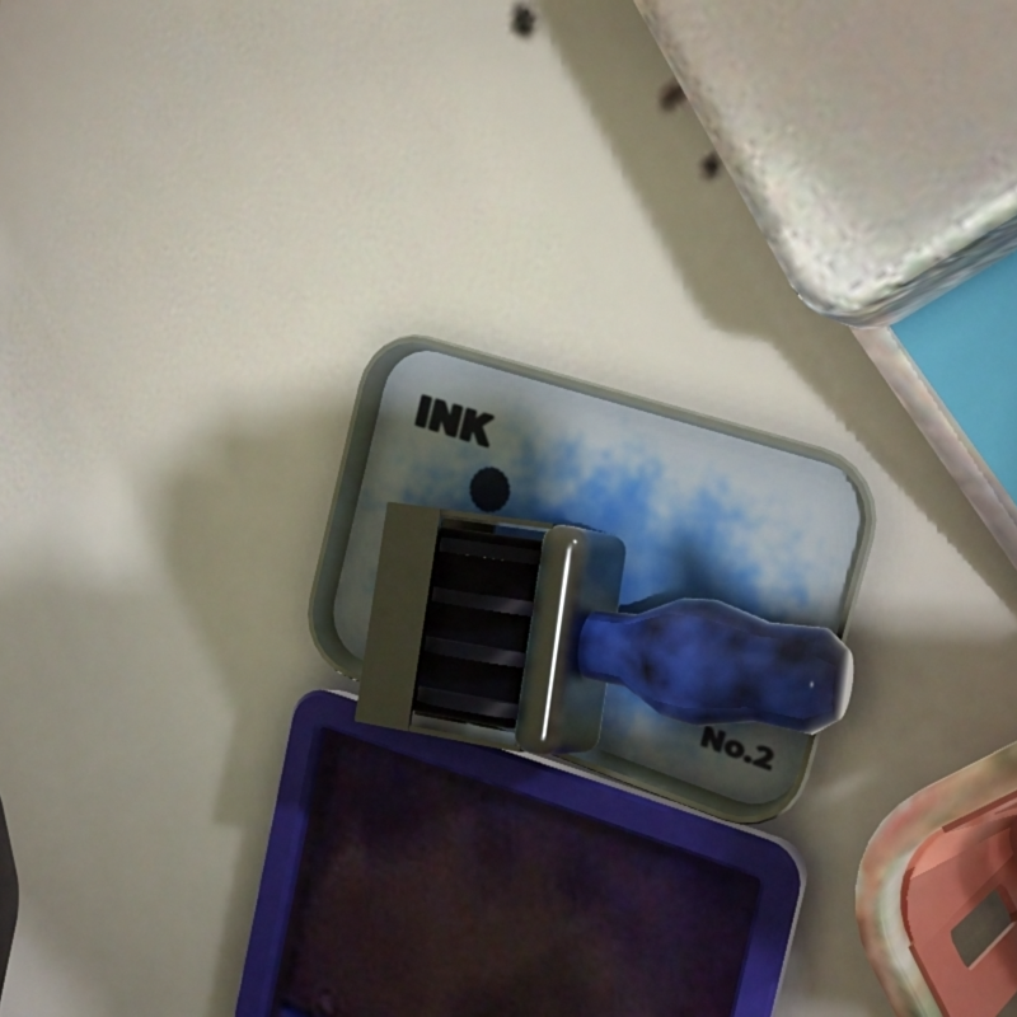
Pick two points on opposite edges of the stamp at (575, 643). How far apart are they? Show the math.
Physical size ≈ 8.7 cm
Edges: (371, 613), (851, 685)
Size in pixels = √((851 - 371)² + (685 - 613)²) = 485 px
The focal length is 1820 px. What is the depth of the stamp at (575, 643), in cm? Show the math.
Depth = focal length × physical size / size in pixels = 1820 × 8.7 / 485 = 32.6 cm
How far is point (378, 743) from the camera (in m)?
0.353
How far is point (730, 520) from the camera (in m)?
0.328
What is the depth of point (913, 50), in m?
0.228
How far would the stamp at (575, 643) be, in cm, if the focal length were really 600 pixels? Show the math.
Depth = focal length × physical size / size in pixels = 600 × 8.7 / 485 = 10.8 cm
